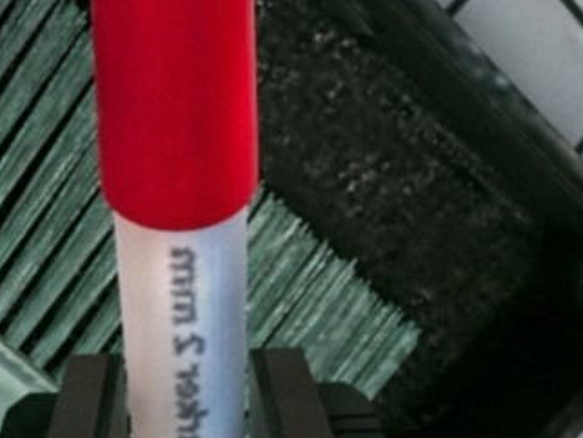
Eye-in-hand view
1. Please report the distance between the lens and the spot at pixel 503,191. [metres] Tell me briefly.
Somewhere near 0.284 meters.
2. Please report the distance between the lens and the spot at pixel 484,355. [metres] Tell me briefly.
Somewhere near 0.289 meters.
3. Please report the distance between the lens and the spot at pixel 82,115. [metres] Tell me briefly.
Somewhere near 0.243 meters.
